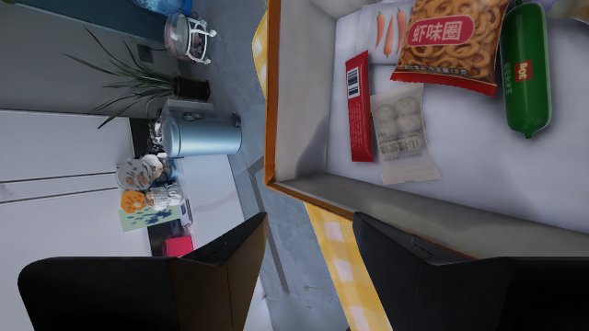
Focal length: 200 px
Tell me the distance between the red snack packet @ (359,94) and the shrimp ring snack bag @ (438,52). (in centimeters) 8.6 cm
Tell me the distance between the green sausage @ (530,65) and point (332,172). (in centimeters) 19.7 cm
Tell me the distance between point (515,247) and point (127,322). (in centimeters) 17.7 cm
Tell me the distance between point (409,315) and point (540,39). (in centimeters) 19.0 cm
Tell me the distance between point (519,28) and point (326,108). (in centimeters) 17.3 cm
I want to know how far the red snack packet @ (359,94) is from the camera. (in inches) 8.8 in
